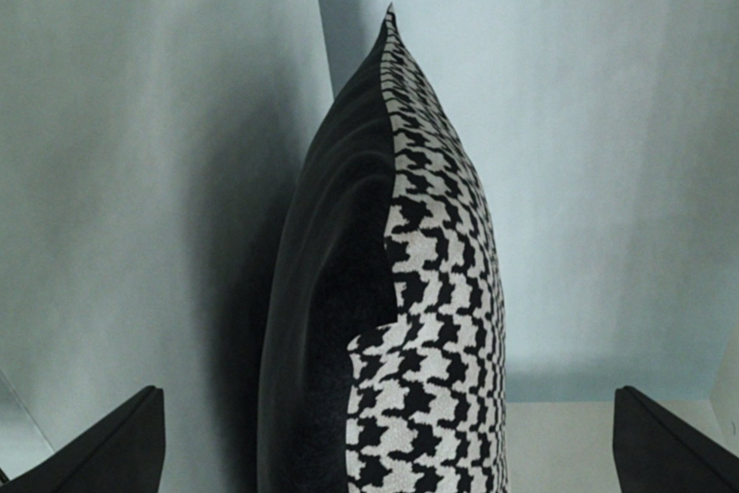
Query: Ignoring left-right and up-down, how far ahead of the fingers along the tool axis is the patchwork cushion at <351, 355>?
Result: ~6.3 centimeters
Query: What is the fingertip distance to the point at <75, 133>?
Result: ~12.8 centimeters
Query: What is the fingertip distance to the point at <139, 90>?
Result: ~16.3 centimeters
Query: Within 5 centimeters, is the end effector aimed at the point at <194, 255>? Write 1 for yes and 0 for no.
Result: 0
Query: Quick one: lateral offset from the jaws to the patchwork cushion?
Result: 0.8 centimeters to the left
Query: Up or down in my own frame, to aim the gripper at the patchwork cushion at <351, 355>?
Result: down
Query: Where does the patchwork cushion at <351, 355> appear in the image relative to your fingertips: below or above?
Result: above
